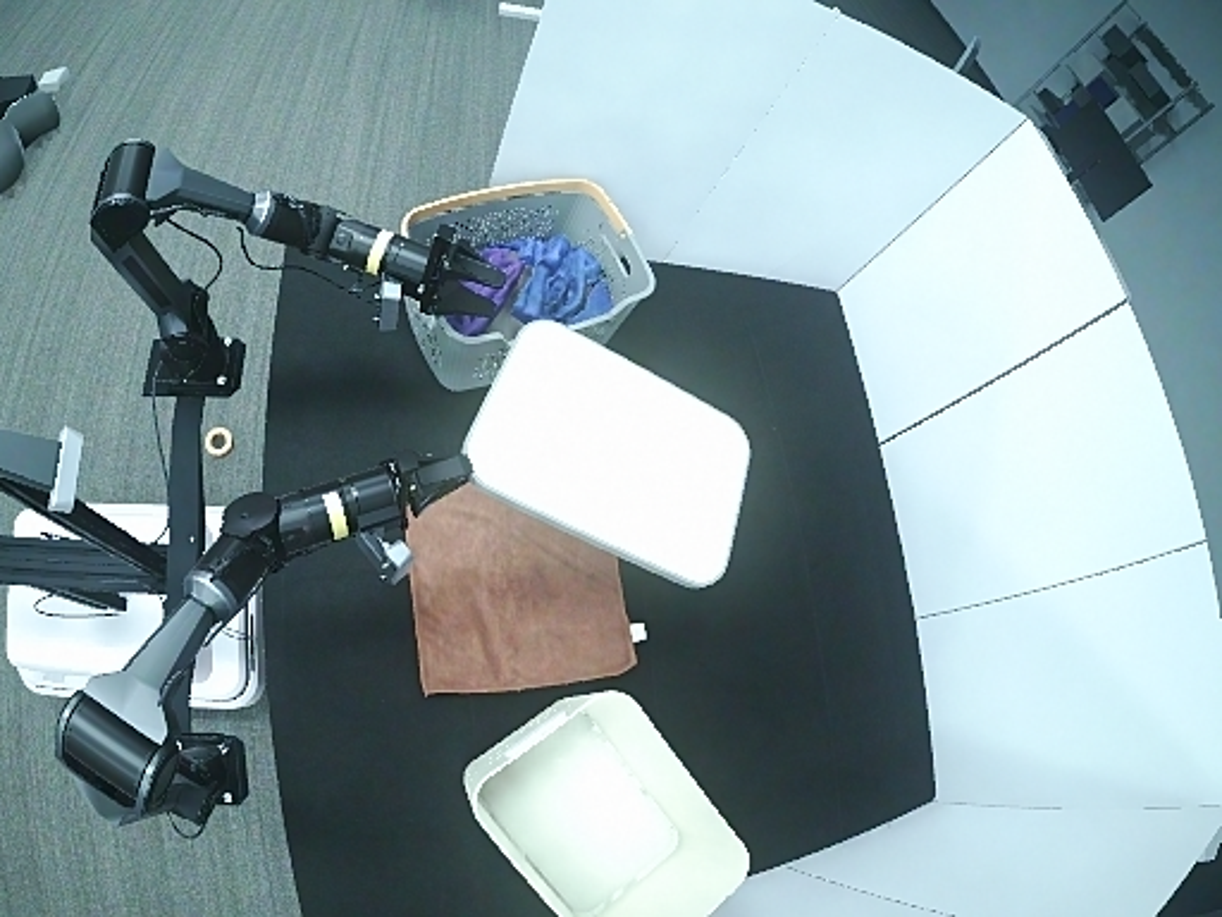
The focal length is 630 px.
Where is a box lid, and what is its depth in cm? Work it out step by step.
Pixel: (540, 428)
Edges: (489, 391), (736, 515)
Size in the image = sqrt((736 - 489)**2 + (515 - 391)**2) = 276 px
True size ~ 34.2 cm
Depth = focal length * true size / size in the image = 630 * 34.2 / 276 = 78.1 cm
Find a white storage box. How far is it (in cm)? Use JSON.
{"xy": [571, 791], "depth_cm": 85.8}
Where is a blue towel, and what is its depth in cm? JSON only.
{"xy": [554, 297], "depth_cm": 103.5}
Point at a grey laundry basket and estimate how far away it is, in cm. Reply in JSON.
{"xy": [578, 204], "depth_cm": 106.0}
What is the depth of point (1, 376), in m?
1.30
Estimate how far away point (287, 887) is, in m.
1.20
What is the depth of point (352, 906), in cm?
69.0
